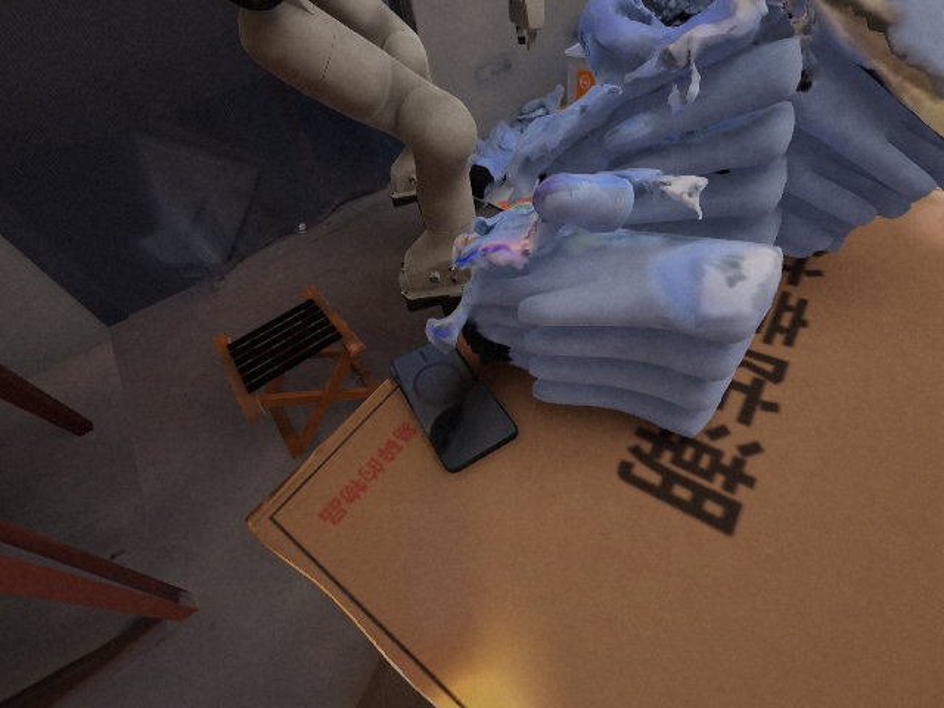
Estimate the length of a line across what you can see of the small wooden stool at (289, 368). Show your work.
Actual span ≈ 26.6 cm
Edges: (241, 409), (343, 323)
Apparent span = √((343 - 241)² + (409 - 323)²) = 133 px
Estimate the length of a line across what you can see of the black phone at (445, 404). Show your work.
Actual span ≈ 7.4 cm
Edges: (417, 421), (483, 383)
Apparent span = √((483 - 417)² + (421 - 383)²) = 76 px
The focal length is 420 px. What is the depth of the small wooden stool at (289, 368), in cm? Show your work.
Distance from the camera = focal length · actual span / apparent span = 420 · 26.6 / 133 = 84.0 cm
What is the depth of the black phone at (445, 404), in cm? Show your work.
Distance from the camera = focal length · actual span / apparent span = 420 · 7.4 / 76 = 40.9 cm
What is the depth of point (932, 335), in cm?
37.9
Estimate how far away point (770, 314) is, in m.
0.42
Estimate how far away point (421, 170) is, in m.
0.74
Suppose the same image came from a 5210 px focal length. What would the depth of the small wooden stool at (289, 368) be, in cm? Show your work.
Distance from the camera = focal length · actual span / apparent span = 5210 · 26.6 / 133 = 1042.0 cm
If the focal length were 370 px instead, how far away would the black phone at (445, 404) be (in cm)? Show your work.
Distance from the camera = focal length · actual span / apparent span = 370 · 7.4 / 76 = 36.0 cm
